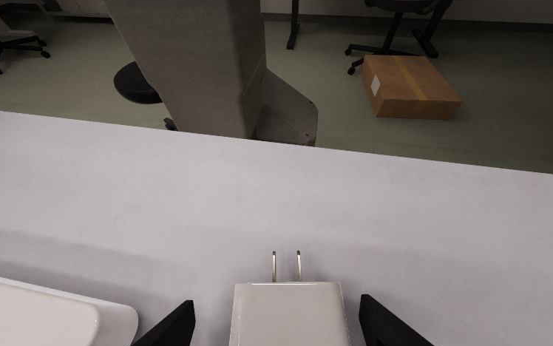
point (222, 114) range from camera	373 mm.
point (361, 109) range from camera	1300 mm.
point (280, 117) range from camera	594 mm.
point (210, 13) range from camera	245 mm.
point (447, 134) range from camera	1139 mm.
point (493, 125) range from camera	1185 mm.
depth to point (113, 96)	1429 mm.
